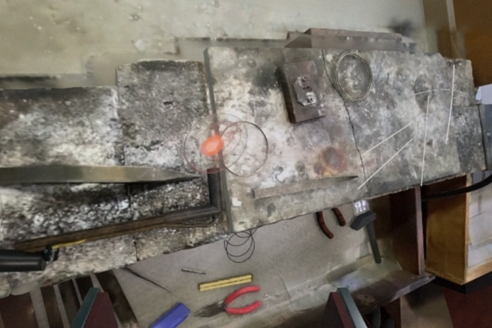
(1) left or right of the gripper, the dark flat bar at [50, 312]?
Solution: Left
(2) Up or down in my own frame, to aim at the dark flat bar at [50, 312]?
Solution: Down
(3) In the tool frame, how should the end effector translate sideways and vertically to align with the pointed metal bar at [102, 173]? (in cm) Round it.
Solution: 11 cm left and 3 cm down
